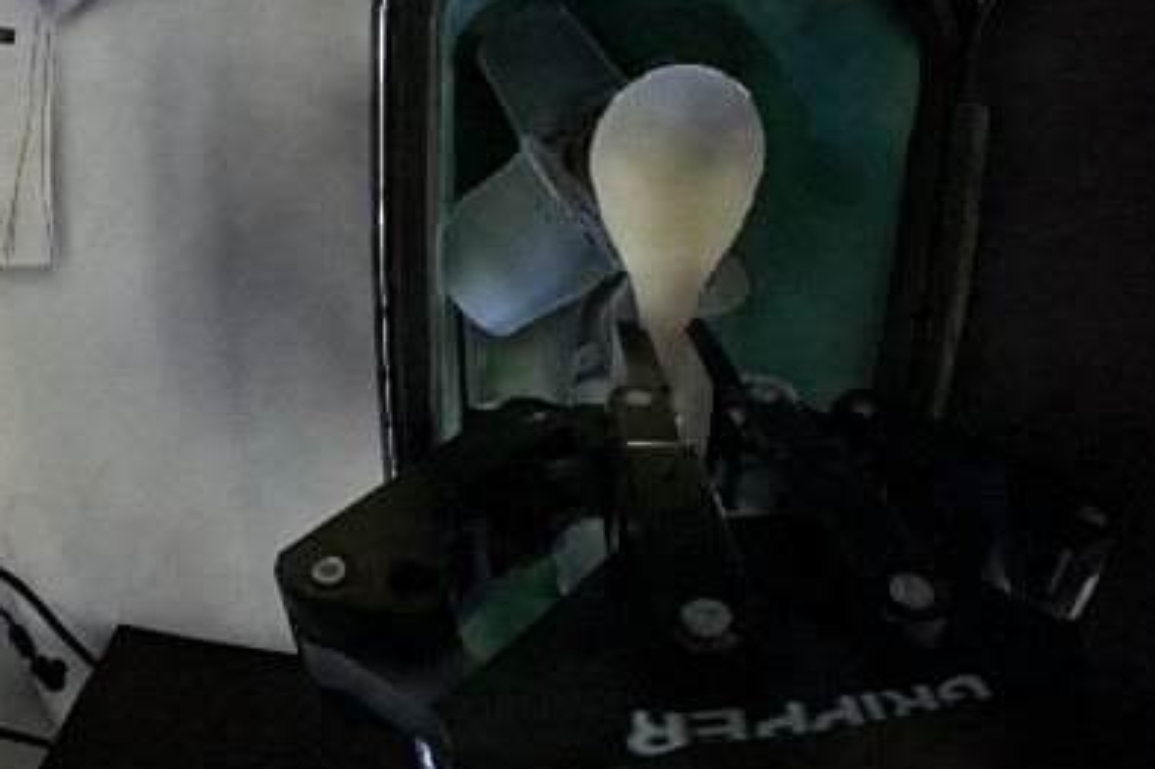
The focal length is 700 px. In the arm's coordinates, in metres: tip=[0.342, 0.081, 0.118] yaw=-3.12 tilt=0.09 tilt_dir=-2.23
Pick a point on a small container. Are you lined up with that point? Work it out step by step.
Small container: pixel (511, 225)
Spot straight below the gripper: (598, 270)
Gap right in the picture ≈ -0.033 m
Gap up in the picture ≈ 0.027 m
Picture right, in the arm's axes = (cos(yaw), sin(yaw)) = (cos(-3.12), sin(-3.12)) = (-1.000, -0.022)
Picture up, in the arm's axes = (-sin(yaw), cos(yaw)) = (0.022, -1.000)
Move = gap right × picture right + gap up × picture up = -0.033 × (-1.000, -0.022) + 0.027 × (0.022, -1.000) = (0.034, -0.026) m
New position = tip + move = (0.342, 0.081) + (0.034, -0.026) = (0.376, 0.055) m
Length of the move = √(0.034² + (-0.026)²) = 0.043 m
Lined up (within 0.02 m)? 0.043 ≥ 0.02, so no
